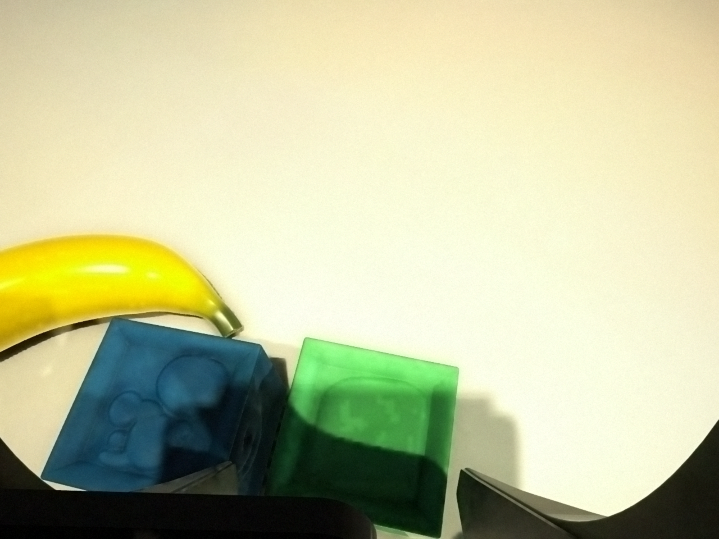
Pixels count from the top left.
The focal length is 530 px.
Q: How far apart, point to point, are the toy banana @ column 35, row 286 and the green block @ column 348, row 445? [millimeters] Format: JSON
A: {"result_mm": 138}
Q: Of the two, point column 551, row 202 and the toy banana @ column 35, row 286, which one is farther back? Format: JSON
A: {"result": "point column 551, row 202"}
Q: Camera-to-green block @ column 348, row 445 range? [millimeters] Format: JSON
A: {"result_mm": 169}
